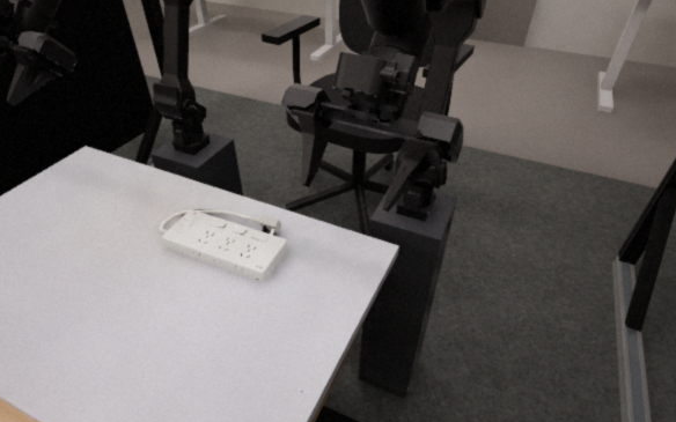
Along the camera's viewing axis, the white power strip @ x=247, y=251 is 73 cm out.
In the real scene, point x=267, y=158 and the white power strip @ x=247, y=251 are separated by 144 cm, point to point.
From the camera, point x=267, y=158 is more distant than point x=667, y=180 by 78 cm.
The depth of point x=656, y=229 is 133 cm.
In the real scene, the power plug @ x=274, y=227 and point x=519, y=295 are separated by 105 cm, point to point.
The photo places the power plug @ x=274, y=227 at a depth of 78 cm.
The distance from the camera to point x=354, y=399 is 119 cm.
